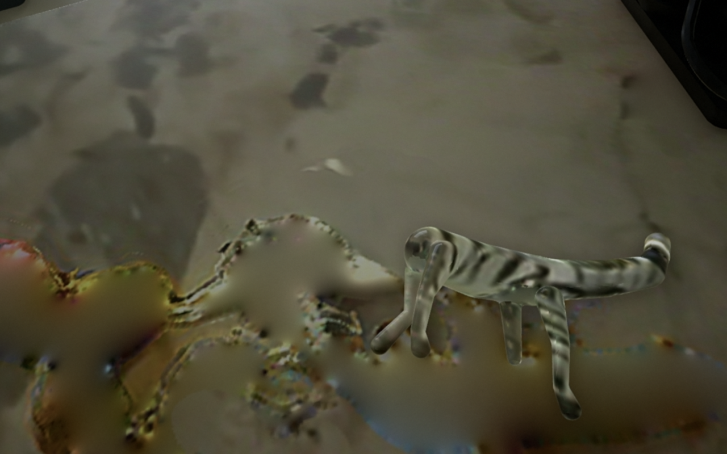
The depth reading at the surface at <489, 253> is 20.1 centimeters.
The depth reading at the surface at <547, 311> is 17.9 centimeters.
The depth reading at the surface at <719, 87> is 21.1 centimeters.
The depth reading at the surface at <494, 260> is 19.9 centimeters.
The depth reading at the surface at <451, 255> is 19.8 centimeters.
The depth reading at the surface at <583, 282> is 19.0 centimeters.
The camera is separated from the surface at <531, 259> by 19.9 centimeters.
